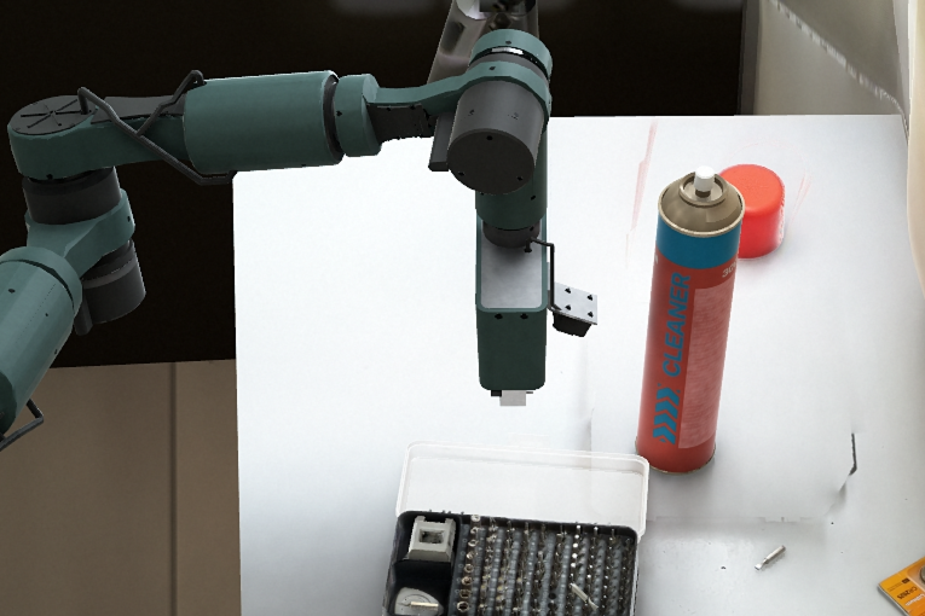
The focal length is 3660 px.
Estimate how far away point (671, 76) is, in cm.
342.3
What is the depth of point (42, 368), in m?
2.19
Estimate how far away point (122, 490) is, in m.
3.51
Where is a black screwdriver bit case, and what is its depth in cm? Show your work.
Location: (537, 512)
Edge pixels: (393, 542), (638, 559)
Size in pixels = sqrt((638 - 393)**2 + (559 - 542)**2) = 246 px
Actual size ~ 16.3 cm
Distance from the camera = focal length * actual size / size in pixels = 3660 * 16.3 / 246 = 242.5 cm
